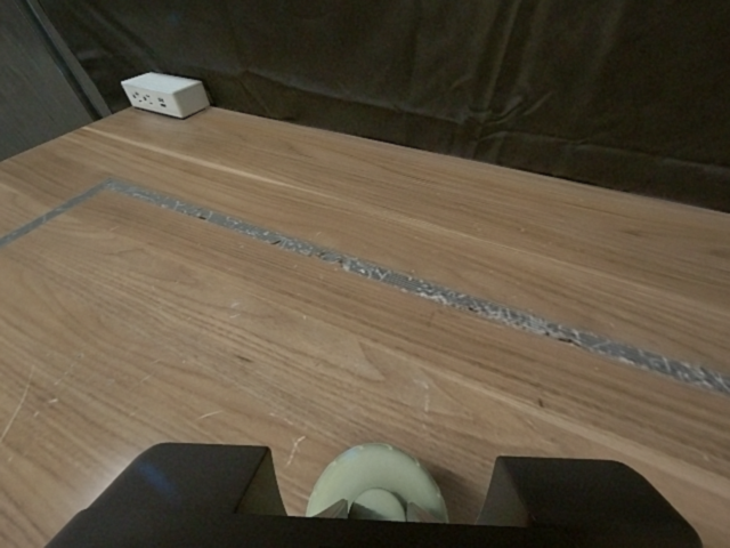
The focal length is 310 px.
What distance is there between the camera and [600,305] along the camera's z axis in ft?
0.960

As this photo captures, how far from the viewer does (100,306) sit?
0.302m

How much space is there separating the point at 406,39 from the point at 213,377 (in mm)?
444

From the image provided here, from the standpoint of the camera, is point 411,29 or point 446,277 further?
point 411,29

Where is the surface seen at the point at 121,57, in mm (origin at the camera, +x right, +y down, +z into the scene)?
(-484, -430, 612)

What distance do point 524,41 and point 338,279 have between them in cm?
33.6

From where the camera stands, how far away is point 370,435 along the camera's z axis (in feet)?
0.732

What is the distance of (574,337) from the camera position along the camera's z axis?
271 mm

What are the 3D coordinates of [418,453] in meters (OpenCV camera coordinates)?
(0.037, 0.125, 0.215)

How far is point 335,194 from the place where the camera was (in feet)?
1.366

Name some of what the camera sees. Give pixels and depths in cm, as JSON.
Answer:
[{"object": "white box", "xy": [191, 96], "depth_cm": 57.5}]

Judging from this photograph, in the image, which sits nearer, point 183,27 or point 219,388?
point 219,388

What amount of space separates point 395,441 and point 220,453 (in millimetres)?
203

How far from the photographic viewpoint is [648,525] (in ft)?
0.117

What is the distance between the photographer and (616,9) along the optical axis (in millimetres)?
298

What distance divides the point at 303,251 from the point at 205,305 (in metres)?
0.113

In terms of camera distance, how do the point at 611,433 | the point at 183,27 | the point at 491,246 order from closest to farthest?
the point at 611,433 → the point at 491,246 → the point at 183,27

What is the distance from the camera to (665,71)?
314mm
